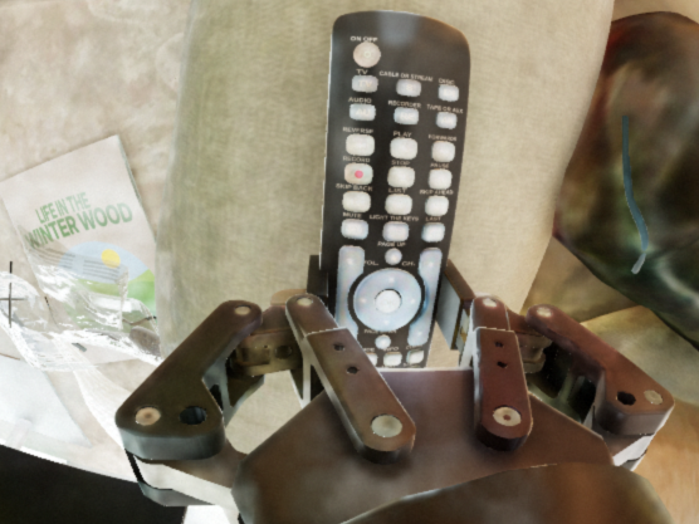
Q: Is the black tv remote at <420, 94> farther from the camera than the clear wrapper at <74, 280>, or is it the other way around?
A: The clear wrapper
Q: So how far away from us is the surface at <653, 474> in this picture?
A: 307 mm
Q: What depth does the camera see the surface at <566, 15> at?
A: 171 mm
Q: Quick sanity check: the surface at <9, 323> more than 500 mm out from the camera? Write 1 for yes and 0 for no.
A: 0
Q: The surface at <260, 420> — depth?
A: 270 mm
